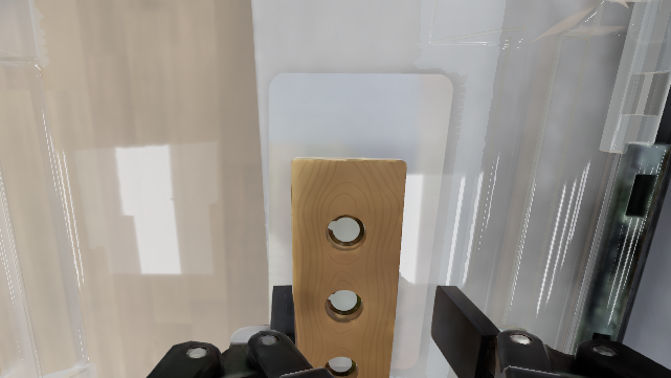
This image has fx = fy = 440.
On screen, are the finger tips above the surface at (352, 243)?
No.
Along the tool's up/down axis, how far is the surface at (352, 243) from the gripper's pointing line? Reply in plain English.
Aligning the fingers with the surface at (352, 243), as seen in the wrist camera, takes a vertical move of 21 mm up.
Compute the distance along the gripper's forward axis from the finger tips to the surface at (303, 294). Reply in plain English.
Along the tool axis, the surface at (303, 294) sits beyond the tool tip by 6 mm.
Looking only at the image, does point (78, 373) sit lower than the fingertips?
Yes.
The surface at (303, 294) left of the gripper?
yes
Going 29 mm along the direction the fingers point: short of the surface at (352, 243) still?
no
